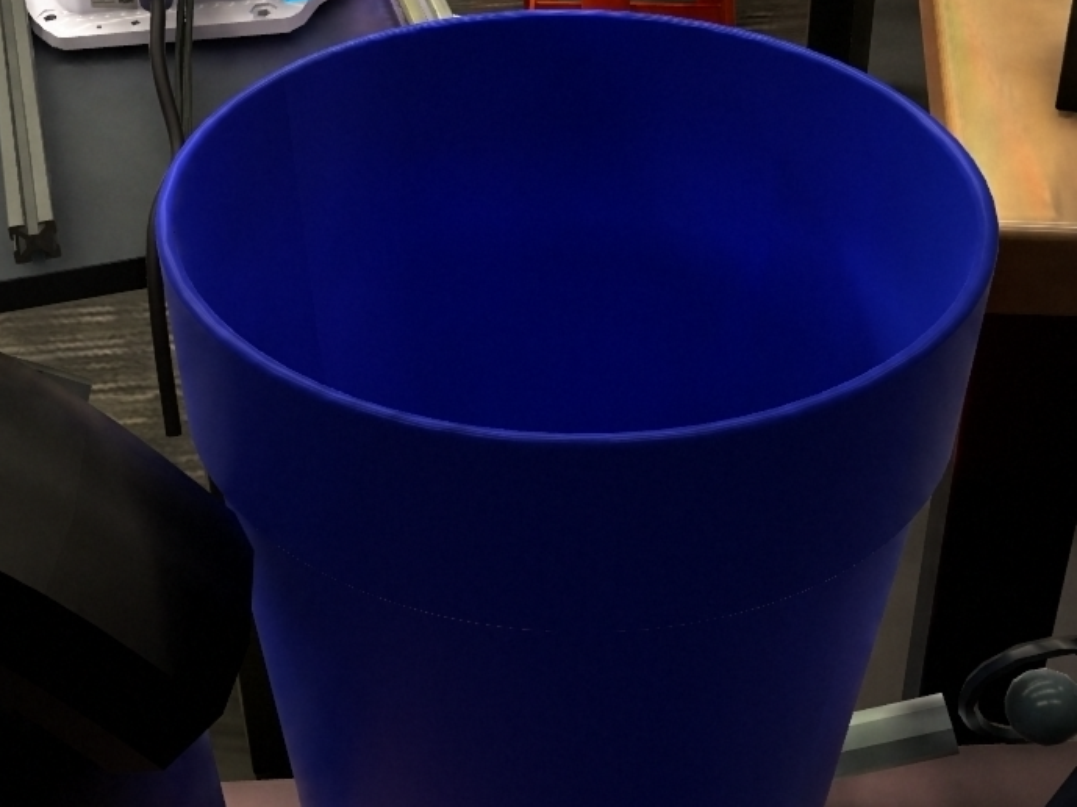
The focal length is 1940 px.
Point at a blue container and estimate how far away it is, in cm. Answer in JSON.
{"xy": [596, 523], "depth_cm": 18.3}
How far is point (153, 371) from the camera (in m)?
2.168
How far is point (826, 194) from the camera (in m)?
0.234
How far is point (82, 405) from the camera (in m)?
0.204
